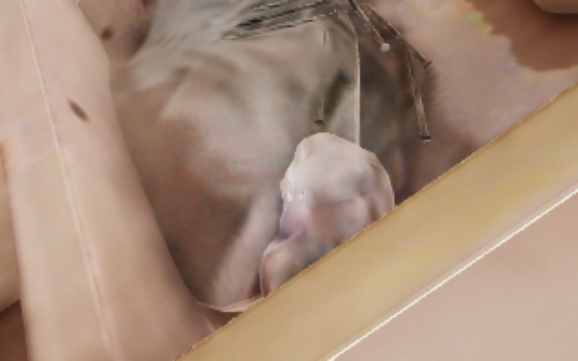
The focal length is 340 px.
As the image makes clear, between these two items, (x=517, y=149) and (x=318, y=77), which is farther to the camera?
(x=318, y=77)

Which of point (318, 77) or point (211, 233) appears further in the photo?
point (318, 77)

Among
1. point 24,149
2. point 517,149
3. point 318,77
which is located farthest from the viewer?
point 318,77

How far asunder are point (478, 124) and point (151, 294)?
0.12 m

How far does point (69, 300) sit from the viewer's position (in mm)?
67

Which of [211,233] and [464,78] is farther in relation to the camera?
[464,78]

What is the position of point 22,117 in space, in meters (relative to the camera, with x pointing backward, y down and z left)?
(-0.089, -0.018, 0.073)

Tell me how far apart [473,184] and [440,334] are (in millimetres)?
98

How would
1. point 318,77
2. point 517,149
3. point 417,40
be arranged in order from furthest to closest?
1. point 417,40
2. point 318,77
3. point 517,149

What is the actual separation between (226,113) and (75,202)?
0.182 ft

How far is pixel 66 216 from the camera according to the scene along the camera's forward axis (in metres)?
0.07

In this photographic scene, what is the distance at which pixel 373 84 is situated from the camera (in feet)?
0.48

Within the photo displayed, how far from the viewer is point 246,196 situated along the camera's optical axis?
0.10 m

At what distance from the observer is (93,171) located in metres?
0.09

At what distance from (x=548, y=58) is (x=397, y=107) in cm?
5.8

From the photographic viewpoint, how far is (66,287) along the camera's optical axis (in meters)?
0.07

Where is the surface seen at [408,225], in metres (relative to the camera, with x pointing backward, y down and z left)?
(-0.046, 0.005, -0.015)

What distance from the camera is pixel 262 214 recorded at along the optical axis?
0.337 feet

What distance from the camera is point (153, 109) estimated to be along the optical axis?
0.399ft

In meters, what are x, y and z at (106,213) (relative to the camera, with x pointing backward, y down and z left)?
(-0.084, 0.008, 0.046)

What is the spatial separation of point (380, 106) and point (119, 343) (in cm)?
12.1

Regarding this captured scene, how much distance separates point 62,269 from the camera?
6.9 cm

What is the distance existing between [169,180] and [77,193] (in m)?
0.03
